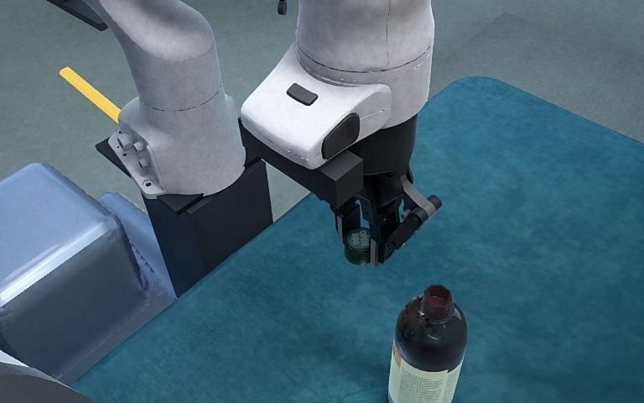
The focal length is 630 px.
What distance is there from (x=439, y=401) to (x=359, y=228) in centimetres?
19.5

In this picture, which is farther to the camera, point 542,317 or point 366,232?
point 542,317

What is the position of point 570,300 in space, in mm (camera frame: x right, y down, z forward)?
(295, 118, 753)

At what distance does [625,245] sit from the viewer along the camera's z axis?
0.808 metres

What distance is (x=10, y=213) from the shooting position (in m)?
0.837

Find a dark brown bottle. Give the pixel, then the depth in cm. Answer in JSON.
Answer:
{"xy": [432, 353], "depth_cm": 54.5}

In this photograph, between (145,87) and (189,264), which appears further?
(189,264)

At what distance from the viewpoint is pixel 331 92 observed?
15.10 inches

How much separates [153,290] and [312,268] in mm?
293

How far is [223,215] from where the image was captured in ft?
3.041

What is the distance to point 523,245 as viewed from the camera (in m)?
0.813

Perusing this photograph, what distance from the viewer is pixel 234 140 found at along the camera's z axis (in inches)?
35.21

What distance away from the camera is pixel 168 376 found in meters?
0.701

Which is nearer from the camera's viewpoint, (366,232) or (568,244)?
(366,232)

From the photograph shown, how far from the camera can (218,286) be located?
30.82 inches

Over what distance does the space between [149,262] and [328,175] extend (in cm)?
95.5

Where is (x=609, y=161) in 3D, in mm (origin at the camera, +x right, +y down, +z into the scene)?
(414, -57, 914)

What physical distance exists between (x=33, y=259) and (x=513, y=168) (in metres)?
0.656
